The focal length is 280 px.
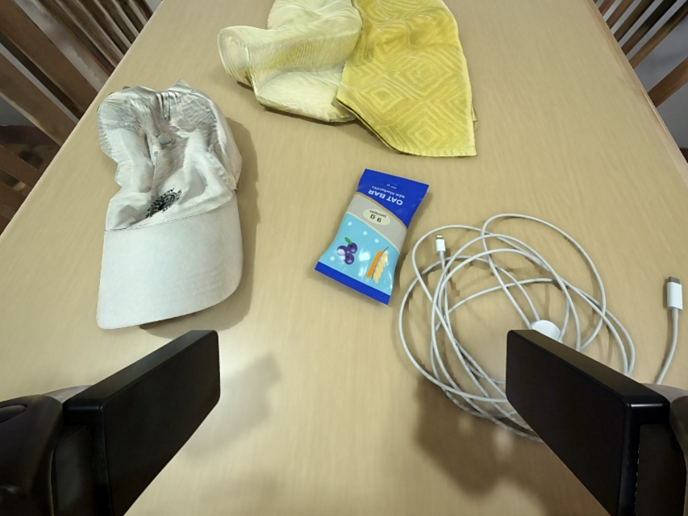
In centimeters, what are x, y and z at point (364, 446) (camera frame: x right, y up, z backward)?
(1.6, -14.1, -21.0)

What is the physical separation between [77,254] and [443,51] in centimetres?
50.2

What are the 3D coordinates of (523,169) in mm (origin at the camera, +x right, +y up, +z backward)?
(211, 103, -318)

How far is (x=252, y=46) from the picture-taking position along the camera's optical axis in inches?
13.15

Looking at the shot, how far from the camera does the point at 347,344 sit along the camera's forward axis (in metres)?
0.242

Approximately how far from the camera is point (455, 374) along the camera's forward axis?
228mm

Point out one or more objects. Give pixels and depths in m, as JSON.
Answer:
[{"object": "blue snack packet", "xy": [373, 226], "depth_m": 0.265}, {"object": "white charging cable", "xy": [577, 330], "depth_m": 0.221}, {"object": "white cap", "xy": [202, 167], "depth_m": 0.261}, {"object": "yellow cloth", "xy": [419, 47], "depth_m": 0.407}, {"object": "brown wooden chair", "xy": [78, 85], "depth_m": 0.547}]

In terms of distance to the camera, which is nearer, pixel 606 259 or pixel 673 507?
pixel 673 507

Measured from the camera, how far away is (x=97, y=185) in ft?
1.070

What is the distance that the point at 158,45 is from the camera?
0.439m

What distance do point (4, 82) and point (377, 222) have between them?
58.6 centimetres

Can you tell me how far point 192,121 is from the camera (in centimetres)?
31.4

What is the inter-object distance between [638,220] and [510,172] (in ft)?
0.456

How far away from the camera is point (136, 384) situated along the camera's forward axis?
0.053 meters

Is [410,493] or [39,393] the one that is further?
[39,393]

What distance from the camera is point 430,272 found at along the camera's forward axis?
268mm

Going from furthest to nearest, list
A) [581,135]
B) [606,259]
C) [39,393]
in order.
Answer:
[581,135] → [606,259] → [39,393]

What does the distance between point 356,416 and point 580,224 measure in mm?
295
